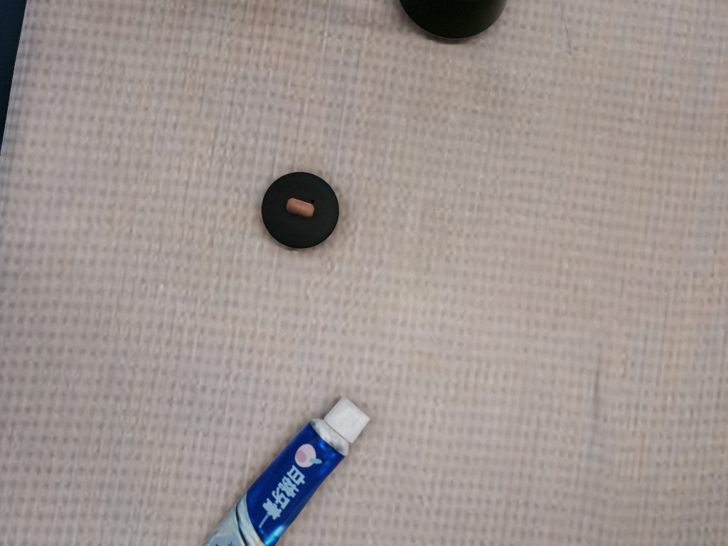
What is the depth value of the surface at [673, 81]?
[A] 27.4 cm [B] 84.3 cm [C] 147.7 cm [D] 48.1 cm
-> [D]
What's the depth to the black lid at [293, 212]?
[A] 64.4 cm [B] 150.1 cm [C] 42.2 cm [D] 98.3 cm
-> [C]
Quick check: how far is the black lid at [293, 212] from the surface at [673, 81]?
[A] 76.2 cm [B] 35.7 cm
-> [B]
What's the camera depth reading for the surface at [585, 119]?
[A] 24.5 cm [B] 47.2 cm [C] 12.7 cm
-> [B]
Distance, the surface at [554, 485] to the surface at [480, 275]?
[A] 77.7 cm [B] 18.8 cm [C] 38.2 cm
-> [B]
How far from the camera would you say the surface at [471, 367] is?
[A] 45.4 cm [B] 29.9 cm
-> [A]
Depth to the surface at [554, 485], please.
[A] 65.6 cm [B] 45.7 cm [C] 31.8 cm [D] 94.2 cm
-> [B]
